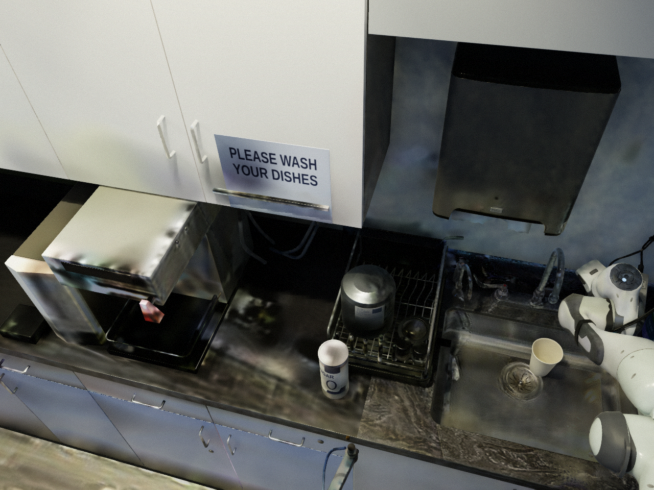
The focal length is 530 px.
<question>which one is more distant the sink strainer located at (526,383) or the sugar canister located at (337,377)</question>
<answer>The sink strainer</answer>
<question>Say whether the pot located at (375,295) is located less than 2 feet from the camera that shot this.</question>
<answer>No</answer>
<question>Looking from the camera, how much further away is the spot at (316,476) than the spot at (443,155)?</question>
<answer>Approx. 1.7 feet</answer>
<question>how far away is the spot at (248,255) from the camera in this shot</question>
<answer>Approx. 5.8 feet</answer>
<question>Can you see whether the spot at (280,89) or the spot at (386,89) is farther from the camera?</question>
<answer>The spot at (386,89)</answer>
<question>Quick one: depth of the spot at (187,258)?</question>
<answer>Approx. 4.4 feet</answer>
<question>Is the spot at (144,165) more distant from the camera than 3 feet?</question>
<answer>Yes</answer>
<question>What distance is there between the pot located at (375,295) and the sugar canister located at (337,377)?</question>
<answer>Approx. 0.8 feet</answer>
